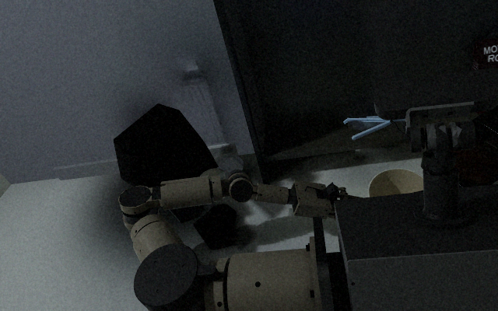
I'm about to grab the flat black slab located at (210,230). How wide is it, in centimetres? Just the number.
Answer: 12.8
